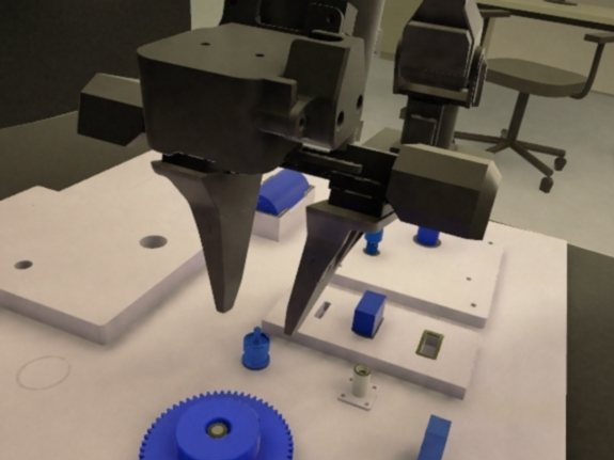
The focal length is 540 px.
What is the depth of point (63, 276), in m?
0.305
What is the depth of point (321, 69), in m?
0.157
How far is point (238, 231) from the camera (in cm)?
26.4
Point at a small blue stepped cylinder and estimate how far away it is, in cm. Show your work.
Location: (253, 347)
Edges: (255, 326), (255, 370)
Size in pixels = 370 - 326 = 44 px
True size ≈ 2.3 cm
Distance = focal length * true size / size in pixels = 540 * 2.3 / 44 = 28.2 cm
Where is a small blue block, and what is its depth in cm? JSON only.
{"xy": [439, 430], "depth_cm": 22.2}
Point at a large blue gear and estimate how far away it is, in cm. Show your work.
Location: (176, 443)
Edges: (140, 451), (293, 451)
Size in pixels = 293 - 140 = 153 px
True size ≈ 6.2 cm
Distance = focal length * true size / size in pixels = 540 * 6.2 / 153 = 21.9 cm
